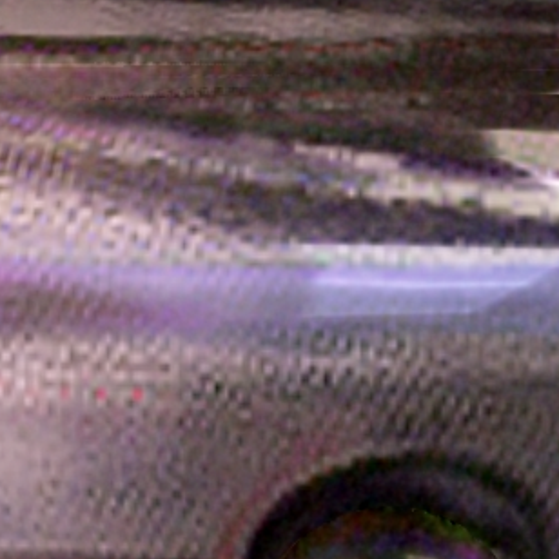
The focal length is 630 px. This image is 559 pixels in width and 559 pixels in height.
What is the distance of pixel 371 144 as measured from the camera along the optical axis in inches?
3.80

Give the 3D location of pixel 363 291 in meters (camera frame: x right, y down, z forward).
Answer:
(0.013, 0.001, 0.098)

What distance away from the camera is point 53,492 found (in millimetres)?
116

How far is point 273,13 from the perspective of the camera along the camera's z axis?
0.104 metres

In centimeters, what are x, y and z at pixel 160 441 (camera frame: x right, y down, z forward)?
(-1.6, 2.3, 10.9)

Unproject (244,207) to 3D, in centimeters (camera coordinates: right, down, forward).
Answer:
(-0.5, -1.2, 10.0)

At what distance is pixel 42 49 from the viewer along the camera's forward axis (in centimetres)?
10.8

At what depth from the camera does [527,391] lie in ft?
0.318

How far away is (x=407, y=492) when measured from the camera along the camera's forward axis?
0.346 feet

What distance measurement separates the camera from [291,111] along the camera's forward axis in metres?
0.100

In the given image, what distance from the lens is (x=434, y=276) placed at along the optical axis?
9.5cm

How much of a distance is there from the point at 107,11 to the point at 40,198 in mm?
34

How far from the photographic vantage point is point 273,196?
9.9 centimetres
